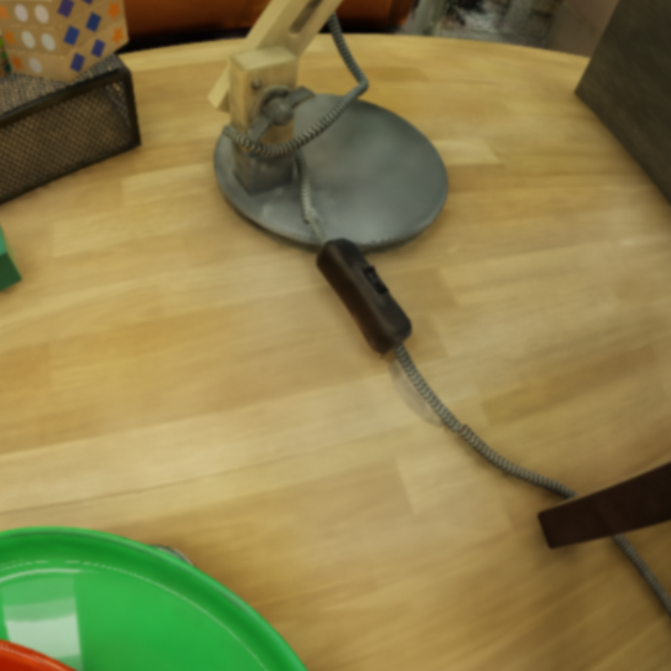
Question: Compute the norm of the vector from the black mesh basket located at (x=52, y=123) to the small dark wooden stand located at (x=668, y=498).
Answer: approximately 34.0 centimeters

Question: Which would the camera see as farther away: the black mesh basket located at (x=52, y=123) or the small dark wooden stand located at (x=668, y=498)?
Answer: the black mesh basket

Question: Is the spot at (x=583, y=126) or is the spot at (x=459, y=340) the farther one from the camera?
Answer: the spot at (x=583, y=126)

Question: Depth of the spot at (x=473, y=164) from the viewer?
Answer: approximately 32.0 centimeters

